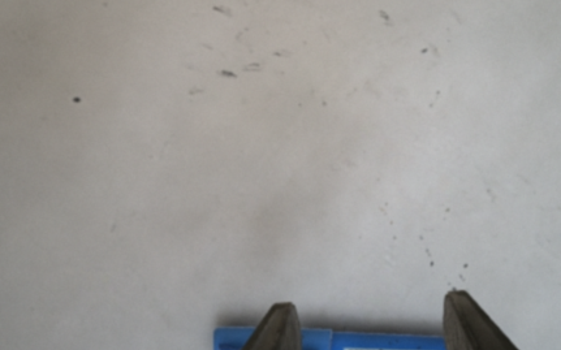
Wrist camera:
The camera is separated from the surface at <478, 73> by 6.8 inches.
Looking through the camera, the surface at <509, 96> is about 6.6 inches away.
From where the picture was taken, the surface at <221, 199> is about 7.9 inches away.
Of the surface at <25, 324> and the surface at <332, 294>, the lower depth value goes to the surface at <332, 294>.
